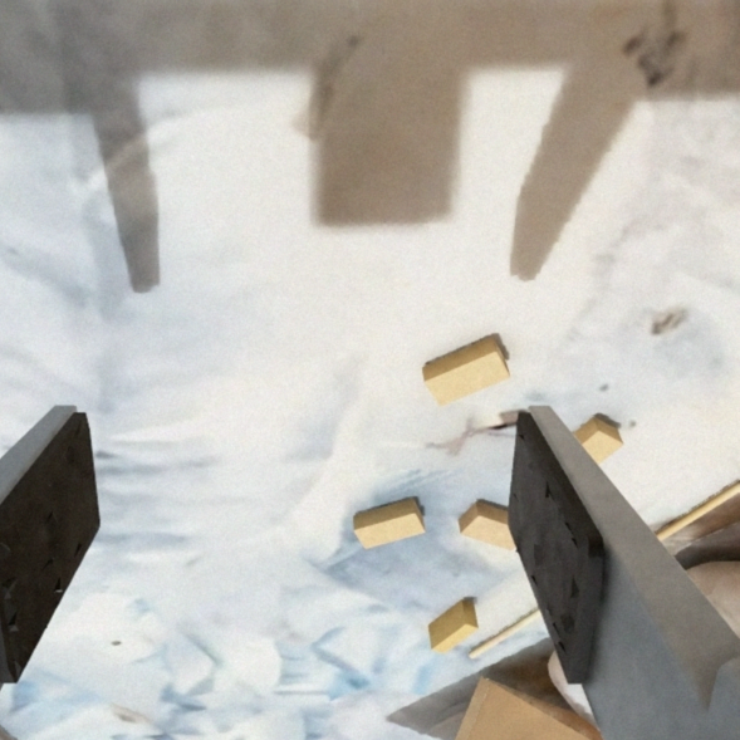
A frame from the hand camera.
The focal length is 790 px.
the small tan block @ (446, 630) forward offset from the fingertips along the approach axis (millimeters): 97
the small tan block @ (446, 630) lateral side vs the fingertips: right
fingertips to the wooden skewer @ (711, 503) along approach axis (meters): 0.083
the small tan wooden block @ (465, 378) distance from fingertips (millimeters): 68
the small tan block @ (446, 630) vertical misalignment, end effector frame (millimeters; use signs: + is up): -112
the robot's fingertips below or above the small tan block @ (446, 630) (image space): above
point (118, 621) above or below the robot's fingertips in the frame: below
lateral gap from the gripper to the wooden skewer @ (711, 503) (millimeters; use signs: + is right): 121
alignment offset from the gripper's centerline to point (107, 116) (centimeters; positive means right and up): [-3.9, 6.0]
